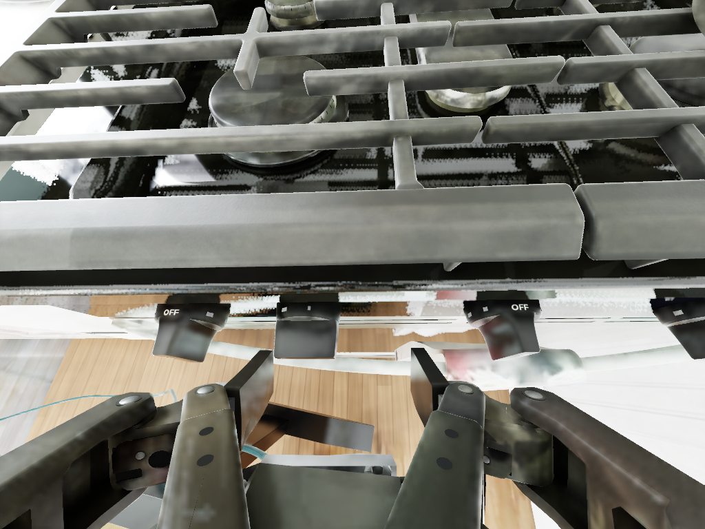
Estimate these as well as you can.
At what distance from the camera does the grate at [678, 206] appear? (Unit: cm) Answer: About 10 cm
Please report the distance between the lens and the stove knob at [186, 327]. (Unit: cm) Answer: About 18 cm
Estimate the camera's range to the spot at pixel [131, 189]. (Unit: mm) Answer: About 202 mm
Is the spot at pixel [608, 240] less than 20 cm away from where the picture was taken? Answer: Yep
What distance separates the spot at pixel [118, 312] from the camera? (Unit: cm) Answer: About 23 cm
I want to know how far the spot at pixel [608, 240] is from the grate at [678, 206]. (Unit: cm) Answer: About 3 cm
